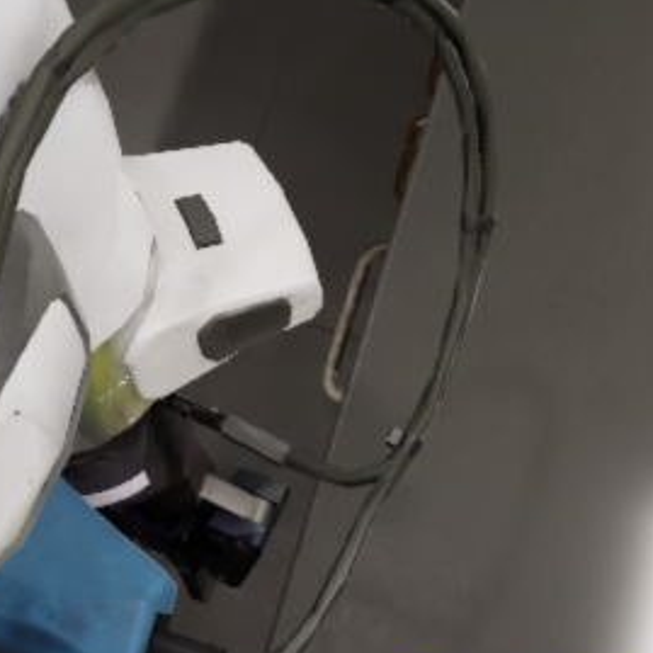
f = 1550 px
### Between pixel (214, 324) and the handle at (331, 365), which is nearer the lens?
Between the handle at (331, 365) and pixel (214, 324), the one closer to the camera is pixel (214, 324).

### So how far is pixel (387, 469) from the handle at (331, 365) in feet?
The 3D distance between pixel (387, 469) and the handle at (331, 365) comes to 1 ft.

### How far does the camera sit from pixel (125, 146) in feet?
Relative to the camera, pixel (125, 146) sits at a depth of 6 ft.

